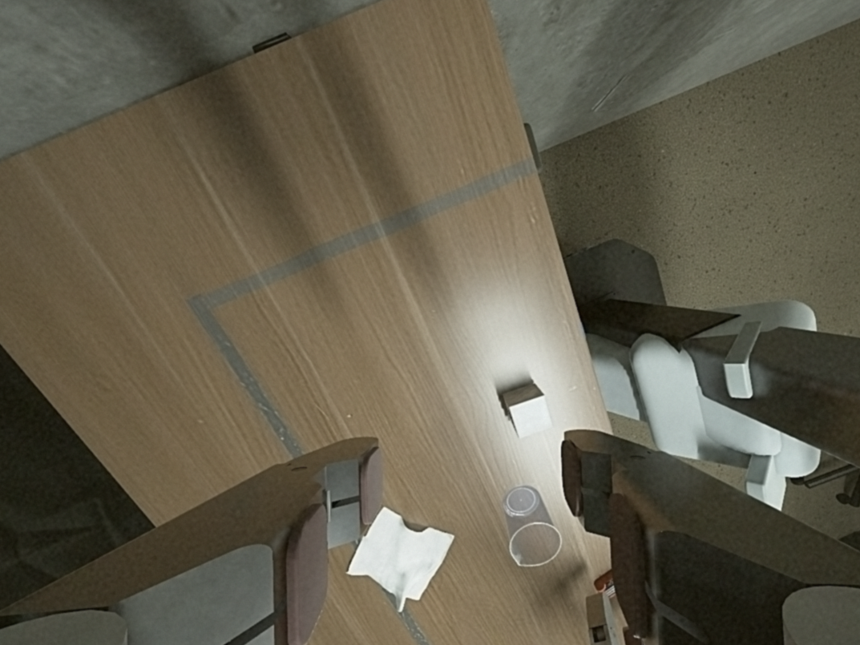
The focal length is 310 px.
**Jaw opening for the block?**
5.5 cm.

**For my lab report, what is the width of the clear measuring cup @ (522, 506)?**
6.8 cm.

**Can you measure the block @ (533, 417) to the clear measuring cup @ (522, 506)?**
14.5 cm.

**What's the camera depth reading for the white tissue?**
53.1 cm.

